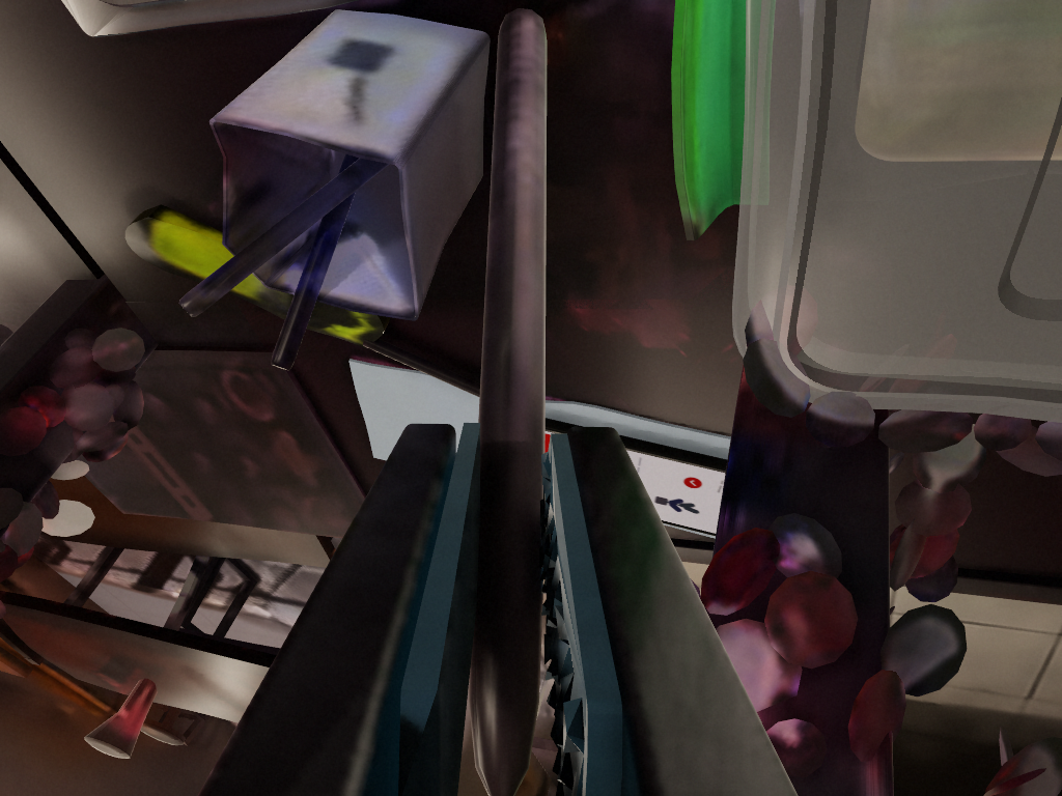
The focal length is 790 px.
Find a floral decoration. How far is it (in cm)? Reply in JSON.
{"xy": [797, 622], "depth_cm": 22.1}
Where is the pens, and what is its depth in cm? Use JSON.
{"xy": [232, 275], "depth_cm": 29.3}
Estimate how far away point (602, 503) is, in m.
0.07
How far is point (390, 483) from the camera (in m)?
0.07
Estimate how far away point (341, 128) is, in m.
0.26
